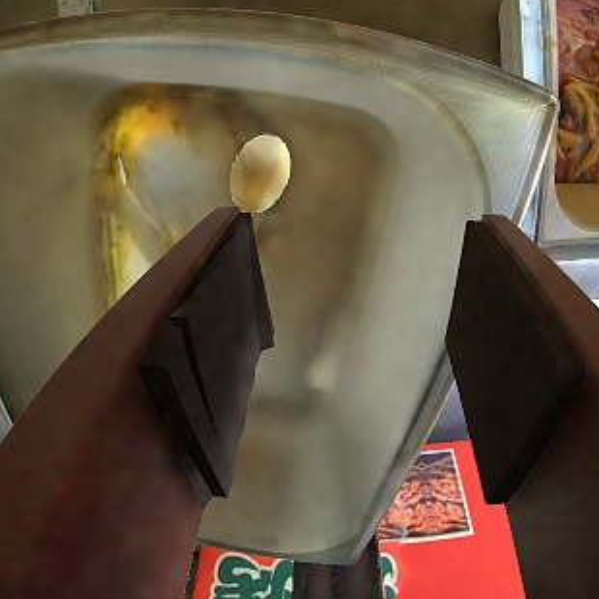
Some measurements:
(1) What is the direct line distance between the serving spoon at pixel 257,167 and the spot at pixel 325,501? Use centimeters.
Solution: 25.5 cm
(2) Is the serving spoon at pixel 257,167 more distant from the camera than 13 cm? (Y/N)
Solution: Y
(3) Give me the range from the camera to the spot at pixel 250,265. Use centimeters.
Solution: 6.1 cm
(4) Which sits closer to the camera, the spot at pixel 358,273 or the spot at pixel 60,188, in this frame?
Solution: the spot at pixel 60,188
(5) Tell me the distance from the camera to the spot at pixel 377,513. Use centimeters.
Solution: 20.4 cm
(6) Depth of the spot at pixel 325,501 from the viewer? Use centimeters.
Solution: 27.1 cm
(7) Looking at this photo, what's the depth of the spot at pixel 333,186? Use centimeters.
Solution: 25.9 cm
